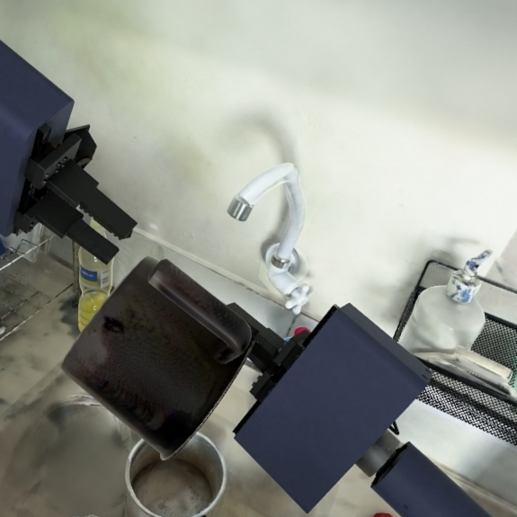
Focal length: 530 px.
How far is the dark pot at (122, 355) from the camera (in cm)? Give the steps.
Real size ≈ 12.1 cm
Edge pixels: (101, 304), (219, 402)
Size in the image = √((219 - 101)² + (402 - 304)²) = 153 px
Depth = focal length × real size / size in the image = 530 × 12.1 / 153 = 41.9 cm
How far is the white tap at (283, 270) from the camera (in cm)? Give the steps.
Real size ≈ 6.7 cm
Edge pixels: (271, 283), (302, 252)
Size in the image = √((302 - 271)² + (283 - 252)²) = 44 px
Depth = focal length × real size / size in the image = 530 × 6.7 / 44 = 80.7 cm
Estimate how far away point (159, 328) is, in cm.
42.6
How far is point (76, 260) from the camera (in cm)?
97.7
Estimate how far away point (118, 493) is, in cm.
88.3
